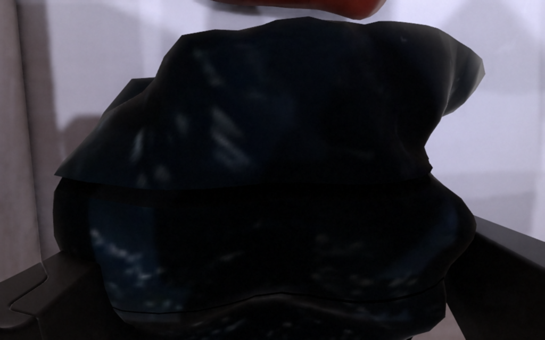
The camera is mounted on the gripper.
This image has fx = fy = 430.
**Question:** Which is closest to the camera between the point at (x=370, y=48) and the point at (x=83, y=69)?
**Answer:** The point at (x=370, y=48) is in front.

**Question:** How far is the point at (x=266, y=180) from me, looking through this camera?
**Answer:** 68mm, roughly.

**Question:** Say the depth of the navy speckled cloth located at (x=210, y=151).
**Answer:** The camera is 65mm from the navy speckled cloth located at (x=210, y=151).

